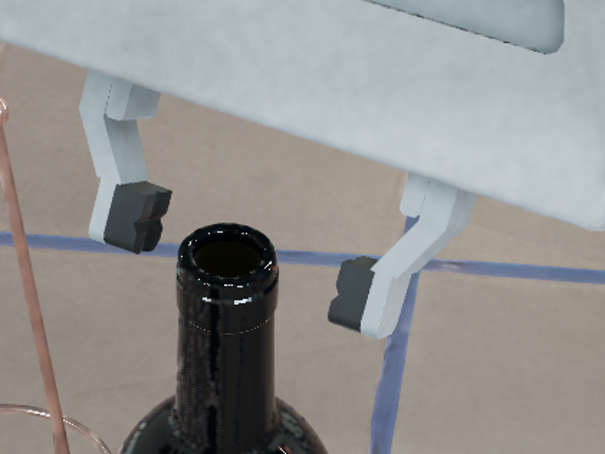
> For the log: distance between point x=203, y=229 and point x=188, y=88 (centimeters)?
Roughly 3.9 cm in a straight line.
> Measure how far point x=342, y=299 and point x=384, y=306 are from each other. (in centimeters)
About 1.2 cm apart.
> how far apart point x=548, y=56 and point x=472, y=56
(in centimeters)
Roughly 1.9 cm.
> What's the depth to point x=203, y=229 (centimeters)?
Maybe 57.1 cm.
> Give me the depth of point x=384, y=306. (in centimeters)
55.4 cm.
